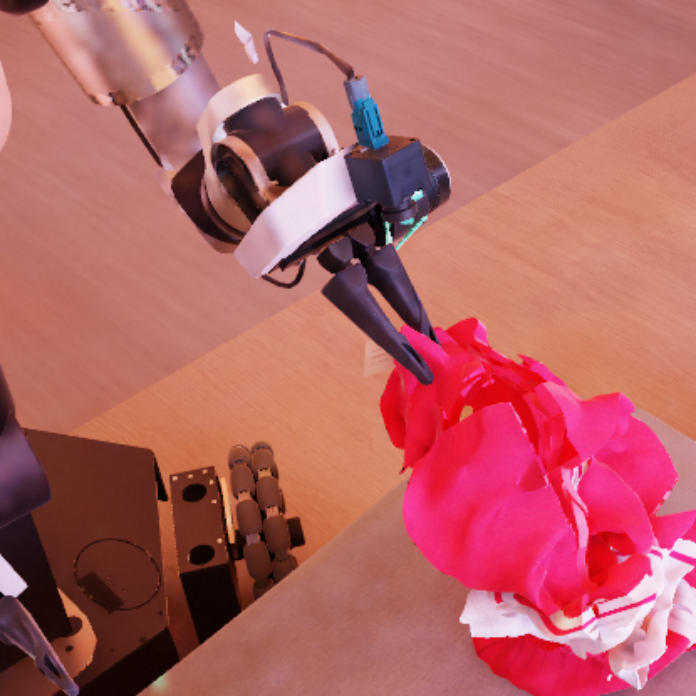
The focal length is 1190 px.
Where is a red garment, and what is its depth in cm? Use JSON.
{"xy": [552, 480], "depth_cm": 66.4}
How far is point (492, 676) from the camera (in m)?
0.77
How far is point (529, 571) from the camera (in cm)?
63.9
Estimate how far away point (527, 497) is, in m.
0.65
